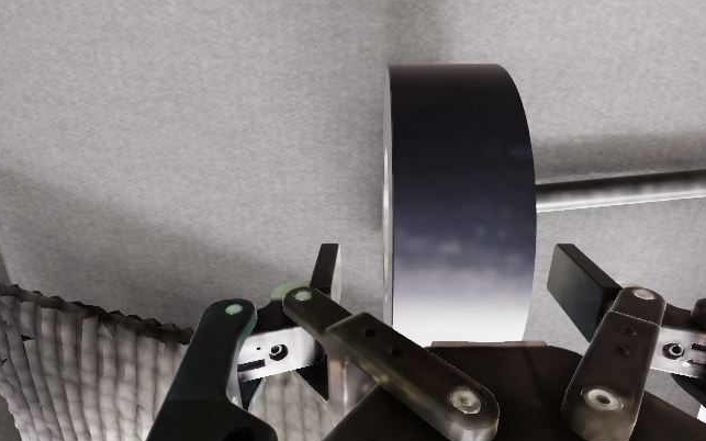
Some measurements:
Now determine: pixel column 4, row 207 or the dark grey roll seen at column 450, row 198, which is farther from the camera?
pixel column 4, row 207
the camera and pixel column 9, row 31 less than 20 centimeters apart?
No.
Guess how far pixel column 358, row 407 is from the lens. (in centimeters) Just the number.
8.0
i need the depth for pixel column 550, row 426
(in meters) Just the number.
0.073
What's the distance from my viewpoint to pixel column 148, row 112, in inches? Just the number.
10.7
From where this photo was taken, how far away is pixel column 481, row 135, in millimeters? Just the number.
136
